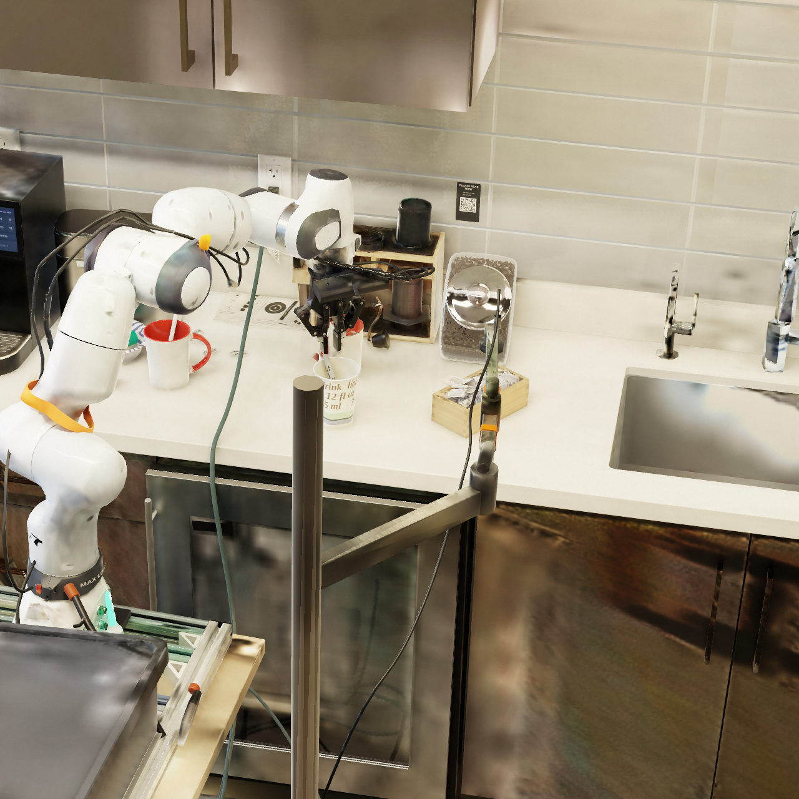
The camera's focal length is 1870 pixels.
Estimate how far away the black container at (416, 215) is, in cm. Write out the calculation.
True span ≈ 11.0 cm
Edges: (412, 250), (414, 197)
Apparent span = √((414 − 412)² + (250 − 197)²) = 53 px
Distance = focal length × true span / apparent span = 1870 × 11.0 / 53 = 388.1 cm
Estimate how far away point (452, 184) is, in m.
3.777
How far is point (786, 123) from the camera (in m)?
3.579
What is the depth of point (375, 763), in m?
3.729
